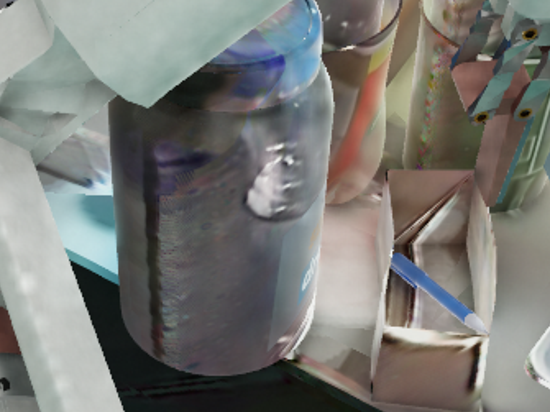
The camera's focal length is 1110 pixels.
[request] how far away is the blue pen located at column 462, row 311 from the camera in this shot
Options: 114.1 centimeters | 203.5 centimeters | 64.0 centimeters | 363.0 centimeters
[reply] 64.0 centimeters
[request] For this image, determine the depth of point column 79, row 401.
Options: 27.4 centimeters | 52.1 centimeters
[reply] 27.4 centimeters
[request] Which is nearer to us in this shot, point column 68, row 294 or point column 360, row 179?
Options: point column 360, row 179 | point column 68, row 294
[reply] point column 68, row 294
